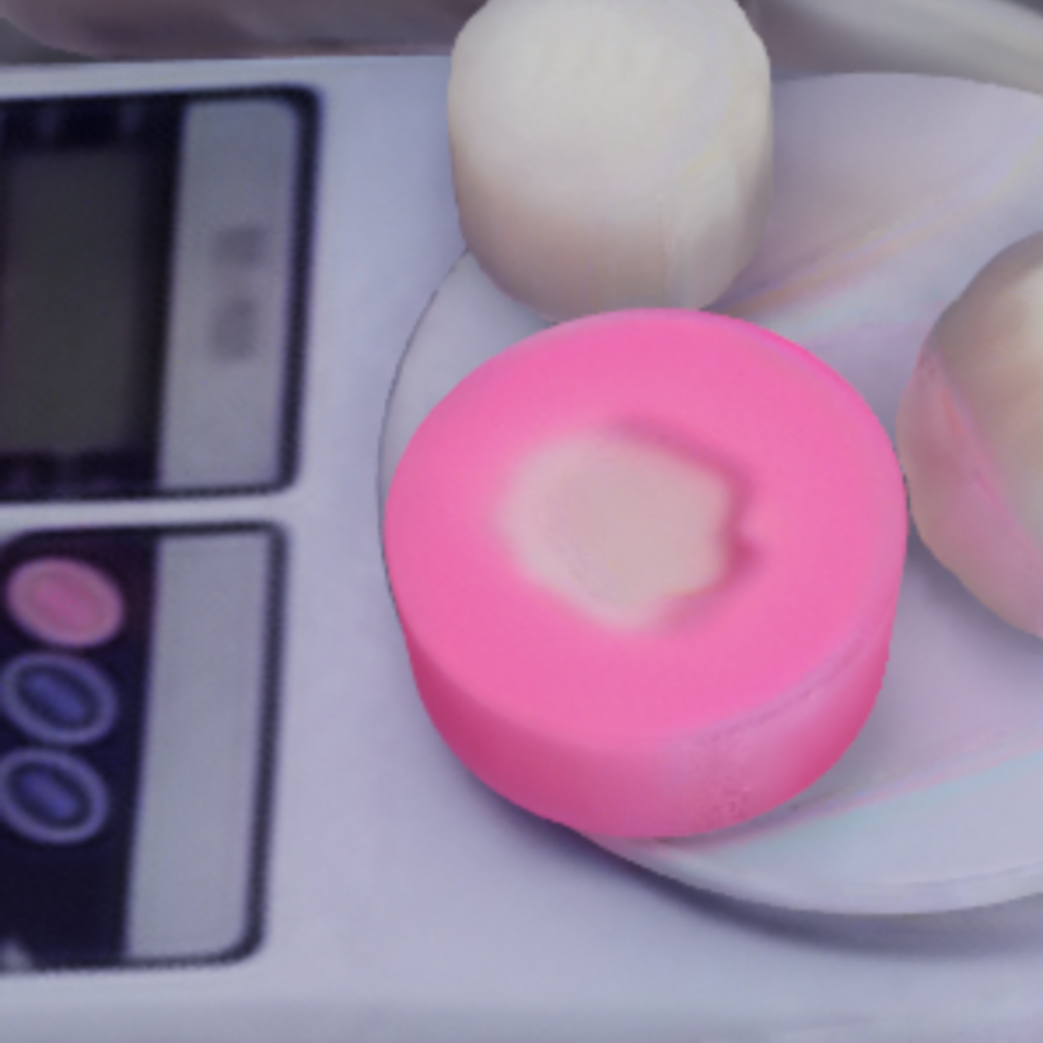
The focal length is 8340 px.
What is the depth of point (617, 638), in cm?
100.6
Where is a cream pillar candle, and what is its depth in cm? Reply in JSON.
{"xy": [596, 92], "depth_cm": 104.6}
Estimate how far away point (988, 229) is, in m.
1.076
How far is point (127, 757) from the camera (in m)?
1.042
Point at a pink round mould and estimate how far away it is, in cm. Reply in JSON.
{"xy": [677, 551], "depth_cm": 101.9}
